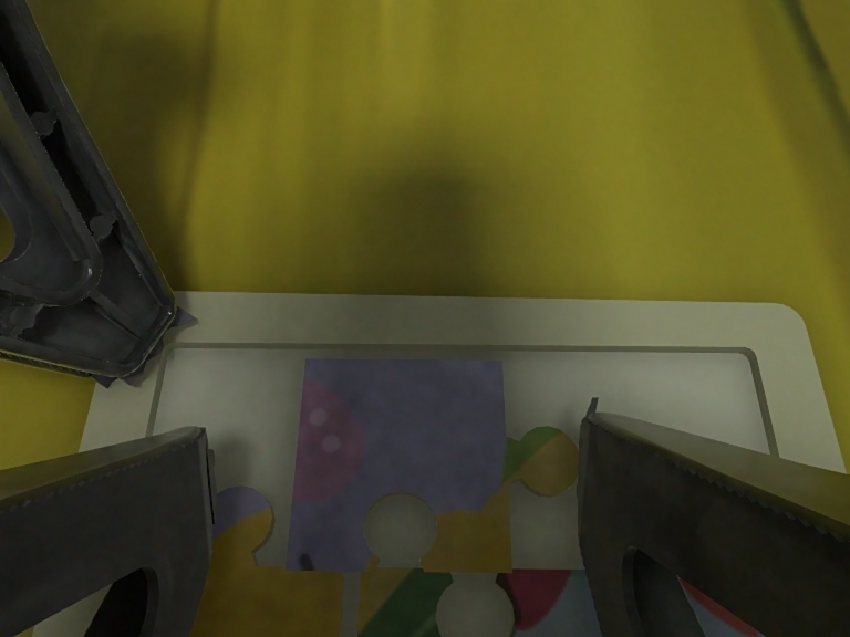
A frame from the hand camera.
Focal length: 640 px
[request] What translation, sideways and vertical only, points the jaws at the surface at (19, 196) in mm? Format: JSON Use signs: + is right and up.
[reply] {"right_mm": -49, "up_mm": 32}
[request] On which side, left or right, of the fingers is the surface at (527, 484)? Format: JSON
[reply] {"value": "right"}
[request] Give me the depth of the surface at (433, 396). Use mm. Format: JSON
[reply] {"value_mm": 94}
